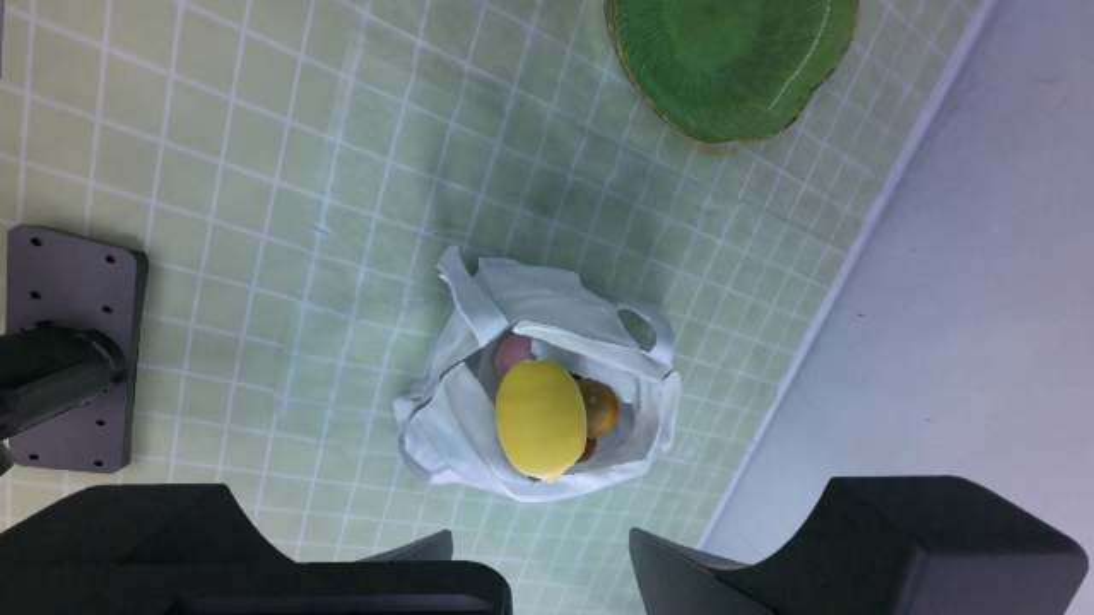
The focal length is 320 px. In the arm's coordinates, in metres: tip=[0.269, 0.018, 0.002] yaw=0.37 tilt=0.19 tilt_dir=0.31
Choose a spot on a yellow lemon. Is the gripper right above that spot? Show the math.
Yellow lemon: pixel (552, 436)
Where the gripper would land: (521, 438)
Error right in the image ≈ 0.018 m
Error up in the image ≈ 0.002 m
Image right, in the arm's axes = (cos(yaw), sin(yaw)) = (cos(0.37), sin(0.37)) = (0.932, 0.362)
Image up, in the arm's axes = (-sin(yaw), cos(yaw)) = (-0.362, 0.932)
Move = error right × image right + error up × image up = 0.018 × (0.932, 0.362) + 0.002 × (-0.362, 0.932) = (0.016, 0.008) m
Target = tip + move = (0.269, 0.018) + (0.016, 0.008) = (0.285, 0.026) m
Distance to move = √(0.016² + 0.008²) = 0.018 m
Lined up (within 0.02 m)? 0.018 < 0.02, so yes
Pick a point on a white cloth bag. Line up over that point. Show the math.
White cloth bag: pixel (429, 429)
Where the gripper would land: (521, 438)
Error right in the image ≈ -0.065 m
Error up in the image ≈ -0.025 m (measured parallel to the ground, though from here the point appears above the landing spot)
Image right, in the arm's axes = (cos(yaw), sin(yaw)) = (cos(0.37), sin(0.37)) = (0.932, 0.362)
Image up, in the arm's axes = (-sin(yaw), cos(yaw)) = (-0.362, 0.932)
Move = error right × image right + error up × image up = -0.065 × (0.932, 0.362) + (-0.025) × (-0.362, 0.932) = (-0.052, -0.047) m
Target = tip + move = (0.269, 0.018) + (-0.052, -0.047) = (0.217, -0.029) m
Distance to move = √((-0.052)² + (-0.047)²) = 0.070 m
Already lined up (within 0.02 m)? 0.070 ≥ 0.02, so no
